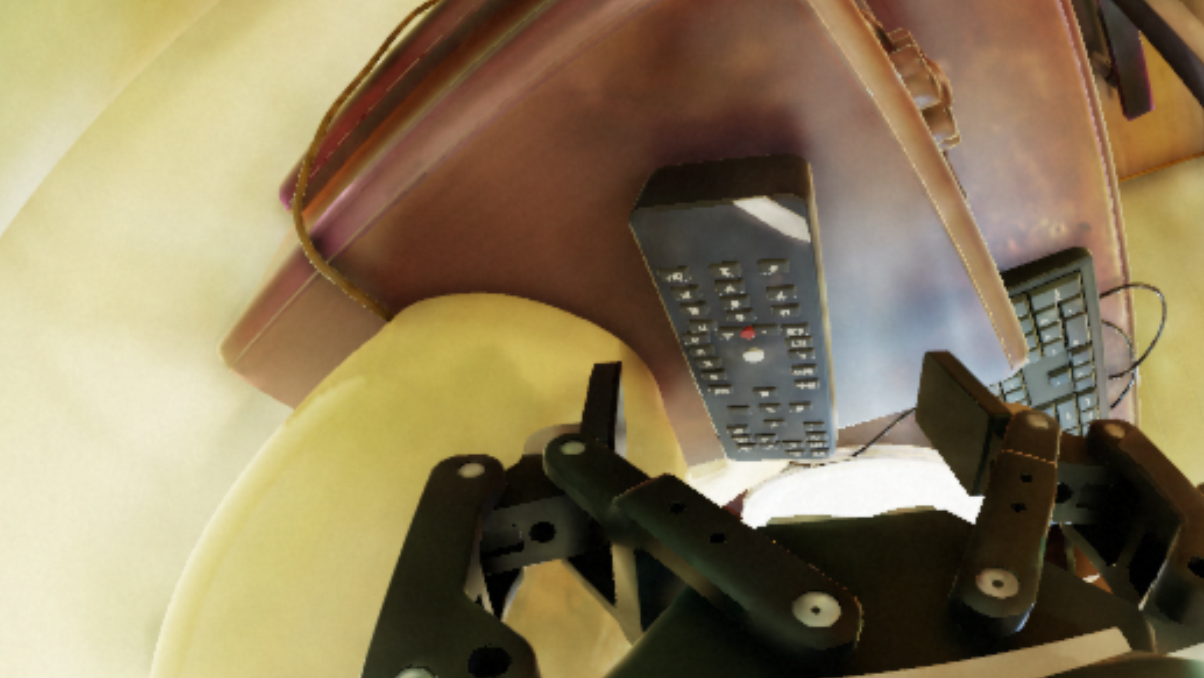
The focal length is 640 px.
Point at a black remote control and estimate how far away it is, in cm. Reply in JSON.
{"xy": [713, 217], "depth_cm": 17.5}
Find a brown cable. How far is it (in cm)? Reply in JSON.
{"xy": [338, 280], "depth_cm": 24.1}
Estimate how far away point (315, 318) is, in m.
0.278
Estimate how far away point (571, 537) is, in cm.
11.6
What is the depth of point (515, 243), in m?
0.226
